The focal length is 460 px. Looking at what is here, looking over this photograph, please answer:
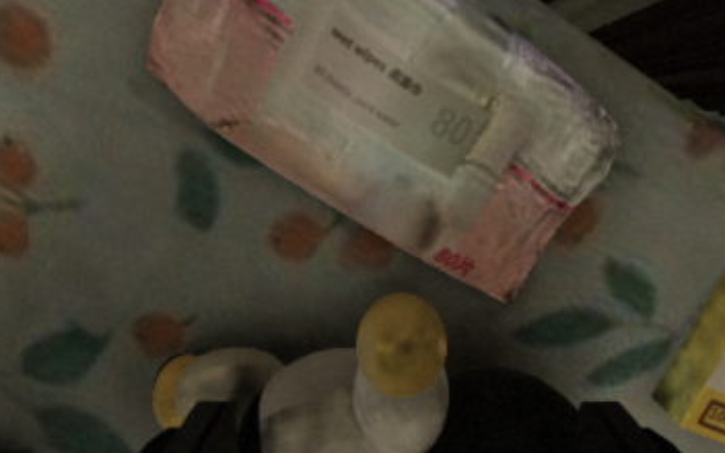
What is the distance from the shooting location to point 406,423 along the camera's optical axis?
0.135m

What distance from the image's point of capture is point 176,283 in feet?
0.679

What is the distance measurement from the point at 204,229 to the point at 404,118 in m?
0.098

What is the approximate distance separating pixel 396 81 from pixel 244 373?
124 mm

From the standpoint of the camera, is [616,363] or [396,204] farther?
[616,363]

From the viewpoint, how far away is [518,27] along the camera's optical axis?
17.6 centimetres

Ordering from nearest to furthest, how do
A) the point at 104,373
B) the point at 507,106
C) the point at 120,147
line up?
the point at 507,106
the point at 120,147
the point at 104,373

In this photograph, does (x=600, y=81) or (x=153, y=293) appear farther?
(x=153, y=293)

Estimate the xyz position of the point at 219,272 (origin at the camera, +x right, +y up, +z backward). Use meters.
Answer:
(-0.061, -0.019, -0.205)

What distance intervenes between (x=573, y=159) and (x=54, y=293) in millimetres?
223

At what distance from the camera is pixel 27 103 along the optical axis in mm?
192

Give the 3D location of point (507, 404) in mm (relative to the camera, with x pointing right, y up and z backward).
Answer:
(47, -56, -148)

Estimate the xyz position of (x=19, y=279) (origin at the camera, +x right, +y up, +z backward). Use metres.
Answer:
(-0.149, -0.022, -0.210)

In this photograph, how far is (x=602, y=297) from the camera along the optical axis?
19.9 centimetres

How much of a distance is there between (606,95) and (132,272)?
0.699 ft

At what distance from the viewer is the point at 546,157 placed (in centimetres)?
16.8

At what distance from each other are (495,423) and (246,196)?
0.420 ft

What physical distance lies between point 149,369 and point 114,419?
0.031 metres

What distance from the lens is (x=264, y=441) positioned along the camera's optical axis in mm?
159

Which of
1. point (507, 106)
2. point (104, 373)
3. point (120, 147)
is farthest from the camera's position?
point (104, 373)

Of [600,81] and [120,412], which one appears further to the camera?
[120,412]

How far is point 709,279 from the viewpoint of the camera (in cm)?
19.5

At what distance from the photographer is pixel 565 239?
195 mm
